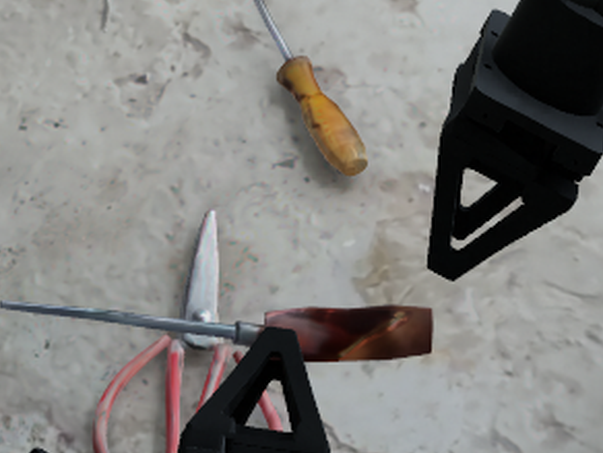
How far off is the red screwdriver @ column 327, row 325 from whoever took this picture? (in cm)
150 centimetres
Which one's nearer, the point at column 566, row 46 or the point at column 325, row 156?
the point at column 566, row 46
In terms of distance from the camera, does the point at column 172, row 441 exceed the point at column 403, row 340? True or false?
true
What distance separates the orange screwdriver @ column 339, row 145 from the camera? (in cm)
185 centimetres
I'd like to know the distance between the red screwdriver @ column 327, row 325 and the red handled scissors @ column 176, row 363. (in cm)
28 centimetres
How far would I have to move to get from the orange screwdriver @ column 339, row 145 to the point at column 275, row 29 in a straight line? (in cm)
9 centimetres
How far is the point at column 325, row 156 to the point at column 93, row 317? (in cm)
40 centimetres
